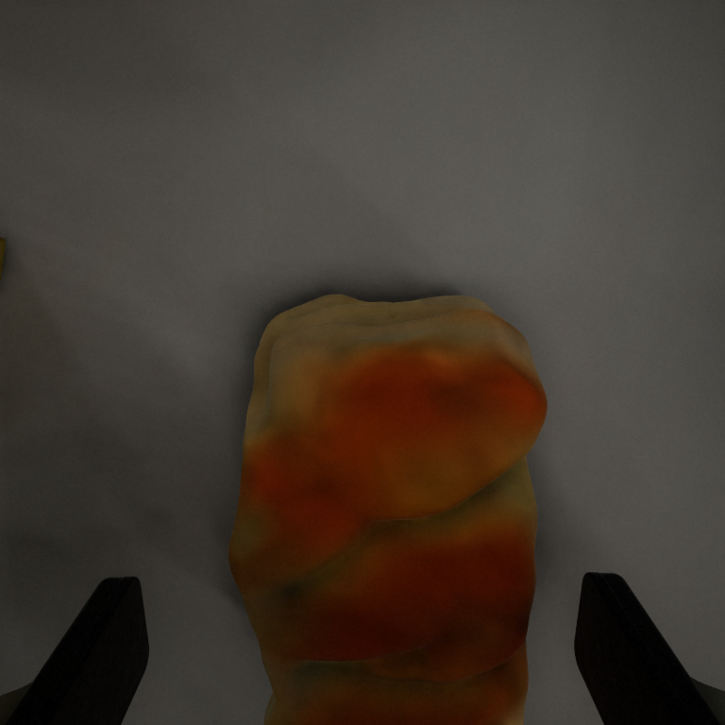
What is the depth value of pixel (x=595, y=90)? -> 0.117 meters
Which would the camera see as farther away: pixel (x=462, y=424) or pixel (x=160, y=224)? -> pixel (x=160, y=224)
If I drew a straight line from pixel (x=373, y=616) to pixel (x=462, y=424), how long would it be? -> 0.040 meters
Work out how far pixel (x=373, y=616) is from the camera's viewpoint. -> 0.102 meters
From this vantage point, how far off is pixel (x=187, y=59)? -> 0.116 meters
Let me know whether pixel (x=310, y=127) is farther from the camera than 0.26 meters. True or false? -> false
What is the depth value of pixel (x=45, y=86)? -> 0.118 meters
